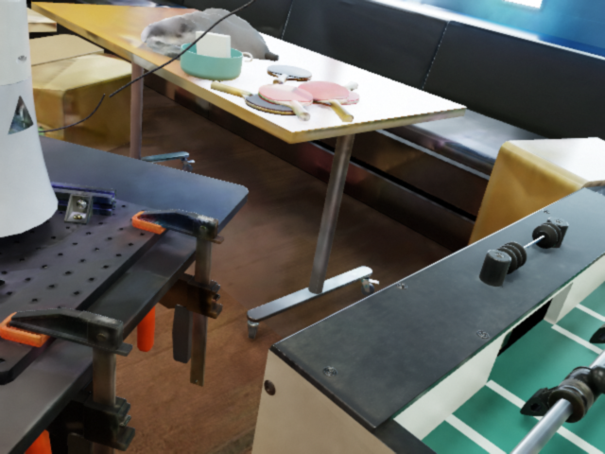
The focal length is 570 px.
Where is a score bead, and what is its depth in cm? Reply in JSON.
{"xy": [548, 230], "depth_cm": 72.3}
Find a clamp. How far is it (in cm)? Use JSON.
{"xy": [191, 291], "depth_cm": 67.7}
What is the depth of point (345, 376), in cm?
46.9
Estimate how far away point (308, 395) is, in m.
0.47
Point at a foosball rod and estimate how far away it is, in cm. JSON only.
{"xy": [559, 407], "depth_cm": 52.6}
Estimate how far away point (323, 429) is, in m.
0.47
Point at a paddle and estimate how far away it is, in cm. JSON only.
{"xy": [283, 77], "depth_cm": 168.9}
